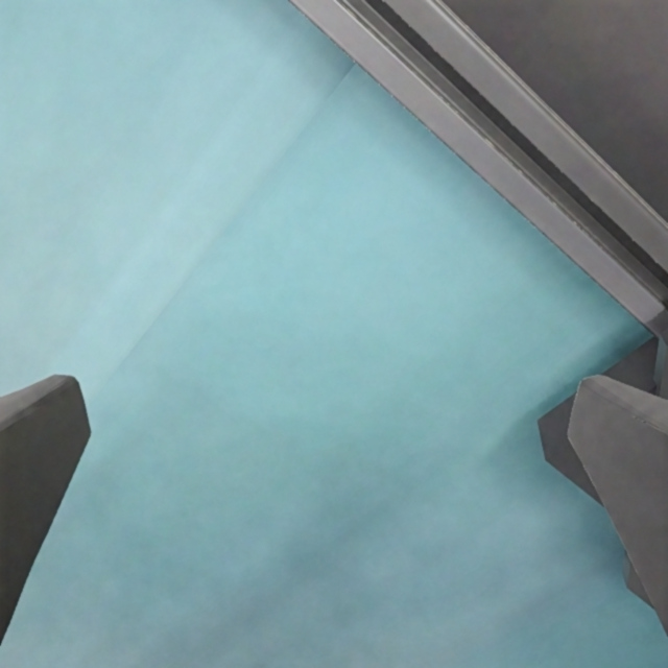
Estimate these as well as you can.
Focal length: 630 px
> Estimate the real-world distance between the point at (347,543) and the point at (32,436).
A. 30.2 centimetres
B. 10.4 centimetres
C. 17.7 centimetres
C. 17.7 centimetres
> Which sits closer to the camera, the point at (347,543) or the point at (32,436), in this frame?
A. the point at (347,543)
B. the point at (32,436)
B. the point at (32,436)
> Could you figure out which of the point at (61,367) and the point at (637,138) is farther away?
A. the point at (61,367)
B. the point at (637,138)
A. the point at (61,367)
> How far is the point at (459,485) from me, looking through this camera?
A. 31.0 centimetres
B. 21.4 centimetres
B. 21.4 centimetres
> From the camera's point of view, is the point at (423,327) or the point at (223,437) farther away?
A. the point at (423,327)
B. the point at (223,437)
B. the point at (223,437)
> How far is it from the point at (61,367) over to the point at (223,437)?
A. 5.9 centimetres
B. 3.2 centimetres
A. 5.9 centimetres
